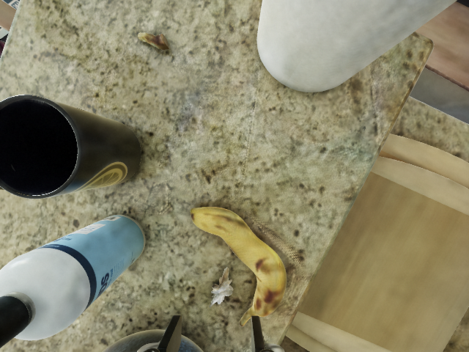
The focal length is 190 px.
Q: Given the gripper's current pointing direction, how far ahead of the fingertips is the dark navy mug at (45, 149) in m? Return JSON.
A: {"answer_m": 0.031}
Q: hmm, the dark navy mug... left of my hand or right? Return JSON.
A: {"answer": "left"}
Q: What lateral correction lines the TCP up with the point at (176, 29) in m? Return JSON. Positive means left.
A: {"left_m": 0.058}
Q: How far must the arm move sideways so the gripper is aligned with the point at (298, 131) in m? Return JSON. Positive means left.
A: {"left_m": -0.097}
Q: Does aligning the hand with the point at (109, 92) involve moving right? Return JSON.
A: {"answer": false}
